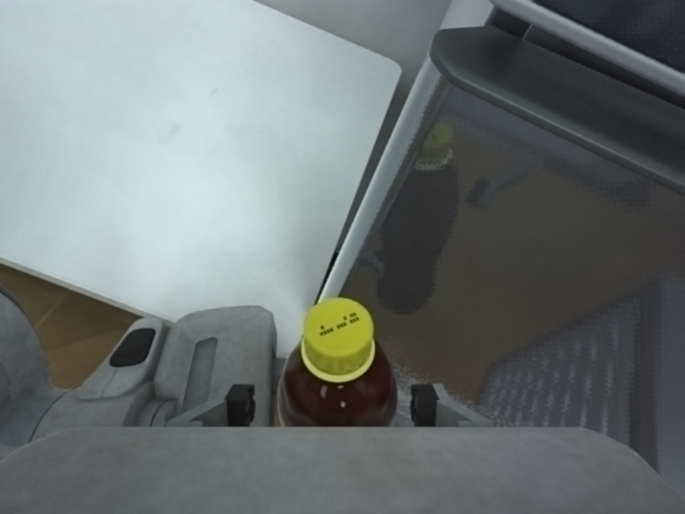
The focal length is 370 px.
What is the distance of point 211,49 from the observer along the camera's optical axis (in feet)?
1.861

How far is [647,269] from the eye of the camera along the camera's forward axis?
0.170 m

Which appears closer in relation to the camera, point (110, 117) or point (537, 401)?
point (537, 401)

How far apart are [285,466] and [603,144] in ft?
0.516

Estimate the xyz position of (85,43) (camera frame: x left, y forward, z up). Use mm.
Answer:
(349, 503, 289)

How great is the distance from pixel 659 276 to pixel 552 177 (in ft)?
0.241

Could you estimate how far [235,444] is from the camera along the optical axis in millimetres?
120

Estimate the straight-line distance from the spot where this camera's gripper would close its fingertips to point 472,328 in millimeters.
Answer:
119

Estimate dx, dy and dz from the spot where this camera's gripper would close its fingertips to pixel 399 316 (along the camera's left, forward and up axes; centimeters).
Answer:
(-4.7, 9.4, 2.4)

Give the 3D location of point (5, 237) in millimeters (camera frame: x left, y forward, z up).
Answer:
(308, 340, 17)

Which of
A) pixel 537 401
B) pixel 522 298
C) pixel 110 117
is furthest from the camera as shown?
pixel 110 117

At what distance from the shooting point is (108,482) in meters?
0.105

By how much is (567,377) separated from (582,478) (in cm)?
17.7

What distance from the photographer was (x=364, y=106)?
1.939 feet

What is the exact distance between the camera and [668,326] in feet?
0.629

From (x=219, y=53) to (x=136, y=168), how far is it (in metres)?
0.264

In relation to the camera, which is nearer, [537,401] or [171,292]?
[537,401]

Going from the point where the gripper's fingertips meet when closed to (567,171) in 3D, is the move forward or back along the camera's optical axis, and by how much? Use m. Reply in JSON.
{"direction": "back", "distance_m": 0.034}

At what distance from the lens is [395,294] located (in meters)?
0.258

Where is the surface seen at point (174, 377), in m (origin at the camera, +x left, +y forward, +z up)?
(0.111, 0.245, -0.079)

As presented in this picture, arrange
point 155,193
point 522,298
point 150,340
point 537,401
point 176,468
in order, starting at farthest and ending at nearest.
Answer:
point 155,193, point 537,401, point 150,340, point 522,298, point 176,468

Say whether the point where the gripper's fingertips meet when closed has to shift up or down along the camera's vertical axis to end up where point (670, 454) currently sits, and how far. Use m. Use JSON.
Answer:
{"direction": "down", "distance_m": 0.091}

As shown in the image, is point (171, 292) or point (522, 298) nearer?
point (522, 298)

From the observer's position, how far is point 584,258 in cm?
17.7

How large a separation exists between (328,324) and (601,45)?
0.133m

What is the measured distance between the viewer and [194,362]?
26.2 centimetres

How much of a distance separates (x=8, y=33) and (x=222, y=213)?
386mm
